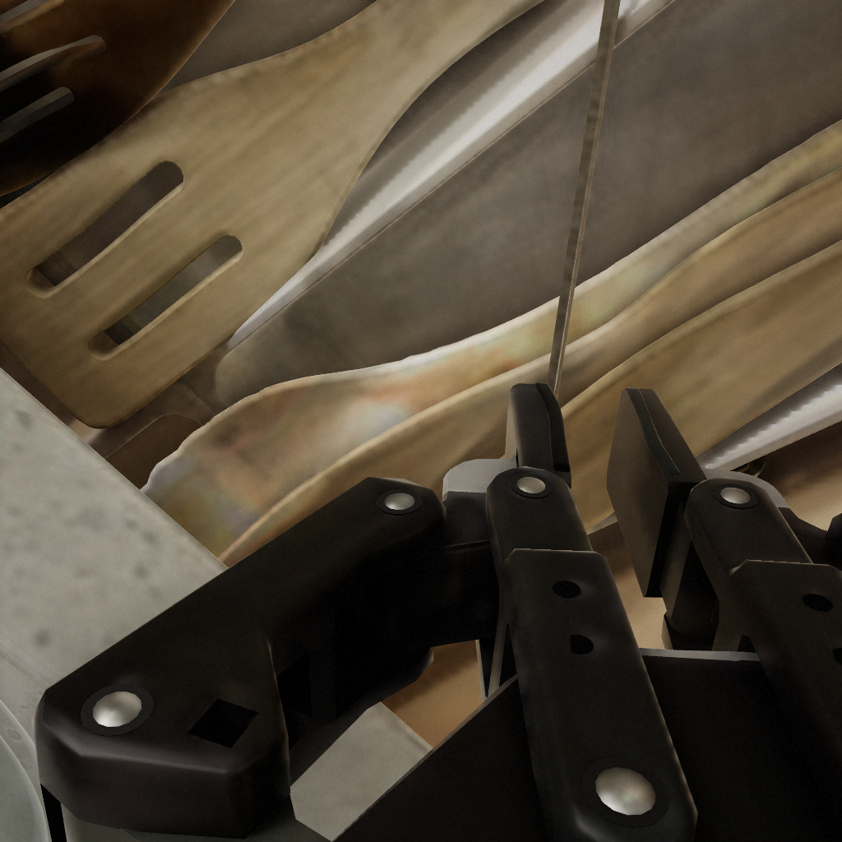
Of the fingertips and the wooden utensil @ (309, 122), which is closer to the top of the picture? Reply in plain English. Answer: The wooden utensil @ (309, 122) is nearer the top of the picture than the fingertips.
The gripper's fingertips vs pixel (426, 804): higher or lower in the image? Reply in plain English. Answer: The gripper's fingertips are higher in the image.
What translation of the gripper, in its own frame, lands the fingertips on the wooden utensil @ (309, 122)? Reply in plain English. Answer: Measured from the fingertips in the tool frame, the wooden utensil @ (309, 122) lies 5.6 centimetres to the left, 4.8 centimetres up and 6.2 centimetres forward.
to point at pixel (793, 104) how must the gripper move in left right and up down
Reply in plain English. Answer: That's 5.6 centimetres to the right and 5.2 centimetres up.
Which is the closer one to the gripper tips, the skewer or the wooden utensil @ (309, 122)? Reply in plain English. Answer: The skewer is closer.
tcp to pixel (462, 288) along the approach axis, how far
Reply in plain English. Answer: 9.6 centimetres more.
